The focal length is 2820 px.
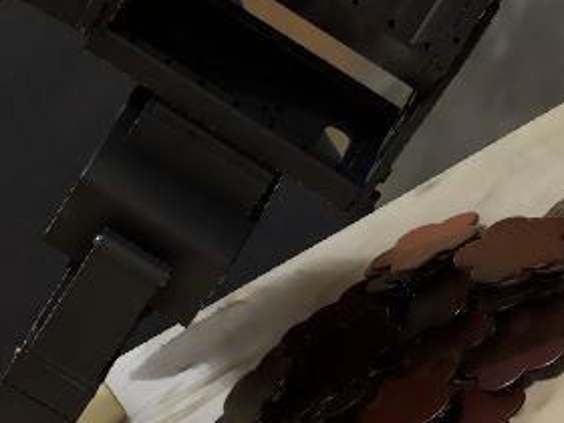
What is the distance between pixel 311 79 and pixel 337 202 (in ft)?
0.146

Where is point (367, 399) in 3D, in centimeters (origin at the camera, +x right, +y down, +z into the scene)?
(2.8, 6.3, 93.7)

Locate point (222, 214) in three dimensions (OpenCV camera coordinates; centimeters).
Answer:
(-1.8, 0.1, 86.0)

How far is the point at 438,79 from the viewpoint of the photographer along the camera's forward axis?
2.644 feet

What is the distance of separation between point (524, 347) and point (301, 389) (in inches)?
3.17

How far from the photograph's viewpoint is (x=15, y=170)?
1136mm

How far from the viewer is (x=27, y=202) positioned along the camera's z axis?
1.142m

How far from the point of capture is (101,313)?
2.852 ft

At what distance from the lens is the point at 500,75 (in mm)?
1665

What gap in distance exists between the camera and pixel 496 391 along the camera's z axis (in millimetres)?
888

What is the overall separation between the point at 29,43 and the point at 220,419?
22.6 cm

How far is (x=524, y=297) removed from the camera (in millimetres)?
919

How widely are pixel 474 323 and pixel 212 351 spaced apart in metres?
0.132

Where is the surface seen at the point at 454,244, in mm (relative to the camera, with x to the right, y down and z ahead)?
(59, 11, 961)

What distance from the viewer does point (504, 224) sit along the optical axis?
948 mm

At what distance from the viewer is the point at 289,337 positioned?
38.85 inches

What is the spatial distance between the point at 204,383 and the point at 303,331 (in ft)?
0.157
